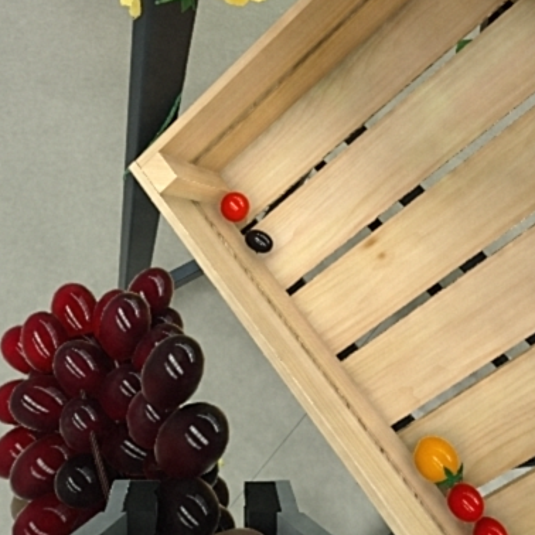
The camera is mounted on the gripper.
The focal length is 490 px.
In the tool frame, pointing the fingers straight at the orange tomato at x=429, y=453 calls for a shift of 17.9 cm to the right and 11.8 cm down.
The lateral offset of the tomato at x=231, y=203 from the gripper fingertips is 2.6 cm to the right.
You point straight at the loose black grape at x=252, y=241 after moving 4.6 cm to the right and 3.9 cm up.
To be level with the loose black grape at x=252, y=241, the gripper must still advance 31.3 cm.
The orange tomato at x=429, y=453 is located 30.8 cm from the end effector's fingertips.
